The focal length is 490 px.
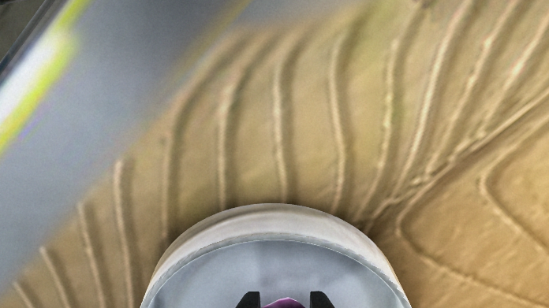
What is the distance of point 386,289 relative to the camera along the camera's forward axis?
0.122 meters

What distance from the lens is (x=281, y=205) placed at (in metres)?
0.111

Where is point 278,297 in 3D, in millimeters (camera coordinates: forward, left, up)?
(123, -1, -36)

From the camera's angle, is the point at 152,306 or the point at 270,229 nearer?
the point at 270,229

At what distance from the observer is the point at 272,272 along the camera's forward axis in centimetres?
12.0

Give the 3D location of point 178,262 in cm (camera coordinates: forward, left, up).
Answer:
(10.3, 2.0, -2.3)

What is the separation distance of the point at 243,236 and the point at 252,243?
16mm

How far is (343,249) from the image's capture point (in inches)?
3.98

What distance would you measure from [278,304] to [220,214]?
2.4 centimetres

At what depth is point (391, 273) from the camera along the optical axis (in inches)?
4.28

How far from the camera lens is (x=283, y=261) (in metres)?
0.118

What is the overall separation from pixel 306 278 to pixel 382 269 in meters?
0.023

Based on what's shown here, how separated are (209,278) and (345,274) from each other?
3.4 centimetres

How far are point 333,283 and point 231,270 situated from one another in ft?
0.084

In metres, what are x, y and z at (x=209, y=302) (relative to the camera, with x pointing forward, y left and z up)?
(0.124, 0.017, -0.038)

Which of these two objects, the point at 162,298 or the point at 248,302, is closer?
the point at 248,302

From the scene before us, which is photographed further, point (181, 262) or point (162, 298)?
point (162, 298)

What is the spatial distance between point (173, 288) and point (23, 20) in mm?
836

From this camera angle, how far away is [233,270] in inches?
4.70

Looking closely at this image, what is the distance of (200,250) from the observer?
0.334ft

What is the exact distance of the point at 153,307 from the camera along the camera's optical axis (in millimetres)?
123
